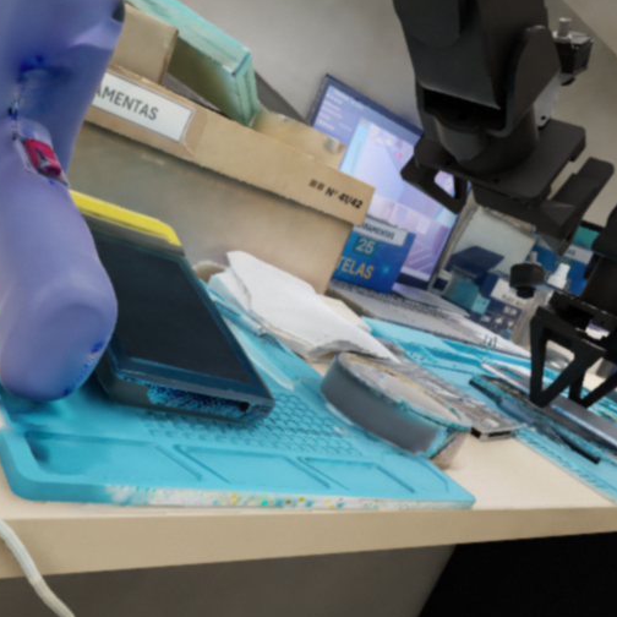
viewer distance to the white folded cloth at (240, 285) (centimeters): 56
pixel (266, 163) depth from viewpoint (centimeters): 58
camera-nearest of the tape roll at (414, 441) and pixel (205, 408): pixel (205, 408)
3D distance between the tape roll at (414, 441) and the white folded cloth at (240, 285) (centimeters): 24
